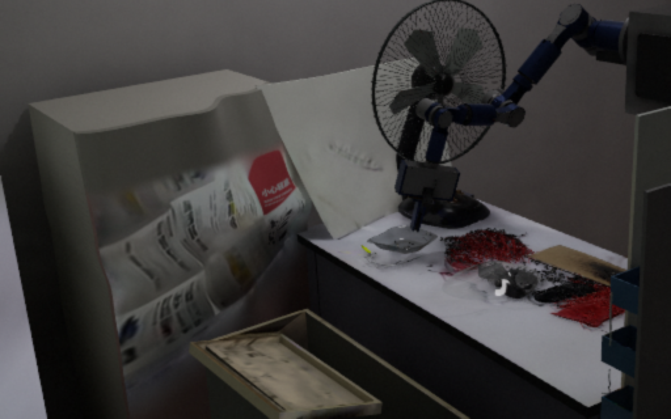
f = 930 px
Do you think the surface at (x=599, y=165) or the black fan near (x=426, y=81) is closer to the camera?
black fan near (x=426, y=81)

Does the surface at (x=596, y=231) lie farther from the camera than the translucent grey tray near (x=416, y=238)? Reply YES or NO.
YES.

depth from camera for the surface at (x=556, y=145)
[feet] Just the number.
12.6

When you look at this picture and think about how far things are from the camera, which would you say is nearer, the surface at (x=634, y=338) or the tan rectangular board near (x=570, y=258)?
surface at (x=634, y=338)

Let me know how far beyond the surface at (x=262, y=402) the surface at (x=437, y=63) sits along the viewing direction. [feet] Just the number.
2.3

